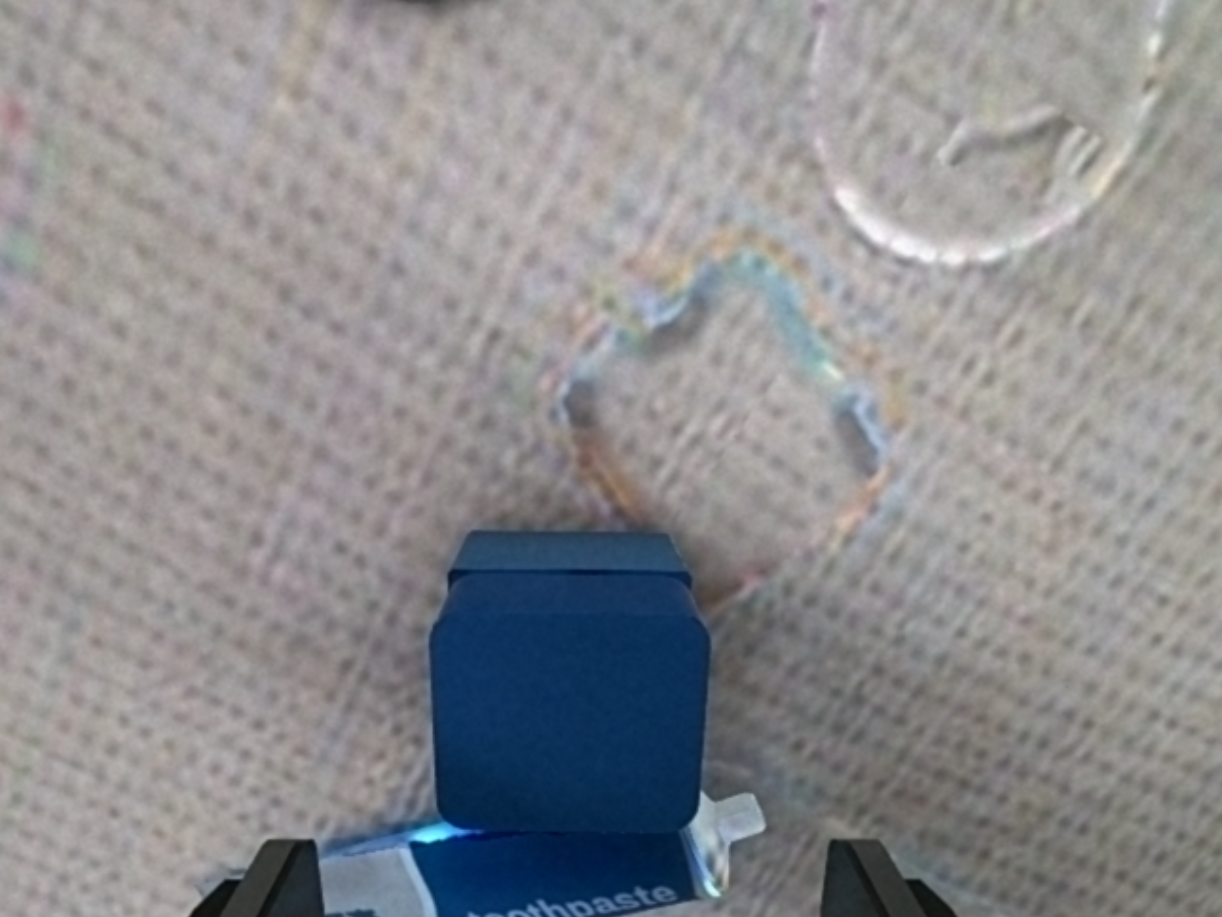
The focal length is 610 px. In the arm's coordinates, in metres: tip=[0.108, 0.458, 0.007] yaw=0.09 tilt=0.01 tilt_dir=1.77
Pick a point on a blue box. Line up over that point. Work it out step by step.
Blue box: pixel (517, 692)
Going straight down, the gripper lands at: (571, 738)
Gap right in the image ≈ -0.012 m
Gap up in the image ≈ 0.012 m
Image right, in the arm's axes = (cos(yaw), sin(yaw)) = (cos(0.09), sin(0.09)) = (0.996, 0.090)
Image up, in the arm's axes = (-sin(yaw), cos(yaw)) = (-0.090, 0.996)
Move = gap right × image right + gap up × image up = -0.012 × (0.996, 0.090) + 0.012 × (-0.090, 0.996) = (-0.013, 0.011) m
Goal = tip + move = (0.108, 0.458) + (-0.013, 0.011) = (0.095, 0.469) m
Distance to move = √((-0.013)² + 0.011²) = 0.017 m
Lined up already (within 0.02 m)? 0.017 < 0.02, so yes
